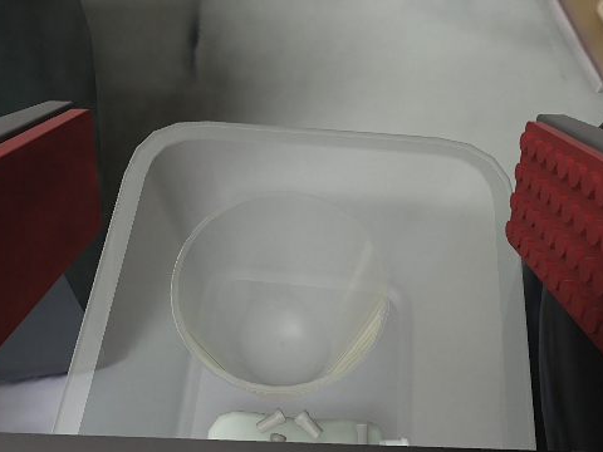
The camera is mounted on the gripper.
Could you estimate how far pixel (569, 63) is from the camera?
Pixel (569, 63) sits about 0.313 meters away.
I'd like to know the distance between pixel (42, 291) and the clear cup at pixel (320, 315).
My estimate is 0.167 meters.
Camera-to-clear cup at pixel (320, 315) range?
Somewhere near 0.240 meters.
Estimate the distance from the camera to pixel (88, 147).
Approximately 0.098 meters.
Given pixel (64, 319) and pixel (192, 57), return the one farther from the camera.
The farther one is pixel (192, 57).
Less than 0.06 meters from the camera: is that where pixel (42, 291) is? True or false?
False.
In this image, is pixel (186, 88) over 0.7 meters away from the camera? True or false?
False.
